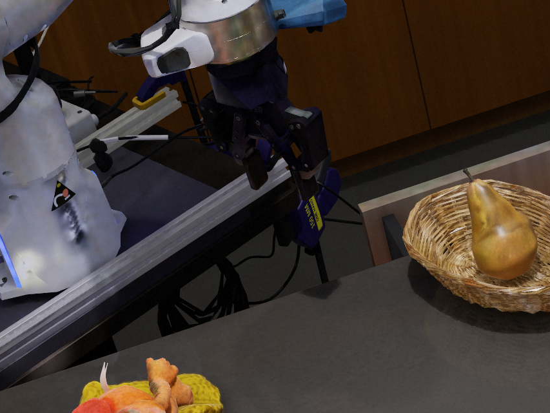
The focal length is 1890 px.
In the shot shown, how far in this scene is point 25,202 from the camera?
215.5 centimetres

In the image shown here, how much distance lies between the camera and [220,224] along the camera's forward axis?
2276 millimetres

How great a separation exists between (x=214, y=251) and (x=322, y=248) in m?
1.443

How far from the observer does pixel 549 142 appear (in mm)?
2209

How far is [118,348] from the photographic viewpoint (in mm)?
3587

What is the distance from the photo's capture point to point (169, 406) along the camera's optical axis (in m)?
1.793

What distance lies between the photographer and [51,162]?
214.2 centimetres

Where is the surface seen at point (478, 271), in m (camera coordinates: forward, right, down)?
(1.937, 0.209, 0.067)

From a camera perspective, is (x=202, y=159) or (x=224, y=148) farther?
(x=202, y=159)

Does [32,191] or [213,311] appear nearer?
[32,191]

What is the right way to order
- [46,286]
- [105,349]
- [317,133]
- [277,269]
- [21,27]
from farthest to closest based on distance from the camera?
[277,269] → [105,349] → [46,286] → [21,27] → [317,133]

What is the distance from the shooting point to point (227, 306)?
236.9 centimetres

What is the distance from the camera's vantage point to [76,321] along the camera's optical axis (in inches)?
85.59

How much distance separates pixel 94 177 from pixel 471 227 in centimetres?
53.5

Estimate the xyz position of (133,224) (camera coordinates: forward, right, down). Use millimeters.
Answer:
(2315, -173, 22)

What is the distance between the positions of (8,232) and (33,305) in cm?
9.9
